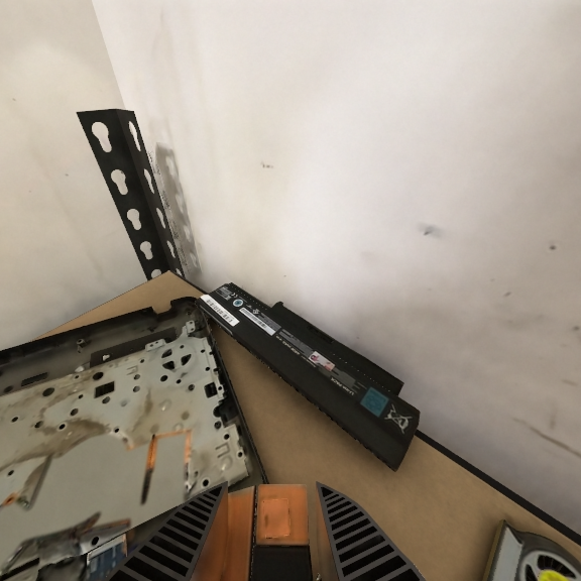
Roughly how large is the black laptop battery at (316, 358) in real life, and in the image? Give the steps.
Actual size ≈ 20.5 cm
Opposite edges: (225, 283), (412, 438)
Apparent size = √((412 − 225)² + (438 − 283)²) = 243 px
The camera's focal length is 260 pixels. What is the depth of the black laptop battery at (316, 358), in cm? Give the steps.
Depth = focal length × actual size / apparent size = 260 × 20.5 / 243 = 21.9 cm
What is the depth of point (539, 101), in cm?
9.5
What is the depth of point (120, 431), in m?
0.176
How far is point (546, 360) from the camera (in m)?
0.134
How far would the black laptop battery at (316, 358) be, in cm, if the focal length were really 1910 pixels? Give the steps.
Depth = focal length × actual size / apparent size = 1910 × 20.5 / 243 = 161.1 cm
